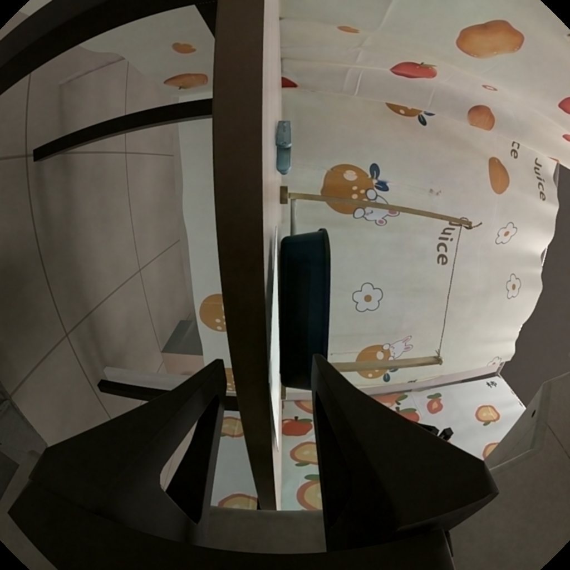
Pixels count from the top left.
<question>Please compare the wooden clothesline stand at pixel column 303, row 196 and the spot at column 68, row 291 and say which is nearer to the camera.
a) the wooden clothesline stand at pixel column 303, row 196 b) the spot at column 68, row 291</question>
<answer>a</answer>
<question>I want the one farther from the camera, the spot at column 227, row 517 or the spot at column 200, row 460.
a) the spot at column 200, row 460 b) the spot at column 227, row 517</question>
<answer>b</answer>
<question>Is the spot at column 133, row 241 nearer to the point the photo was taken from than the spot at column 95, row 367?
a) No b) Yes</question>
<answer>a</answer>
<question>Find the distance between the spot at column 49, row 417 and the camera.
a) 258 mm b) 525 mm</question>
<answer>b</answer>
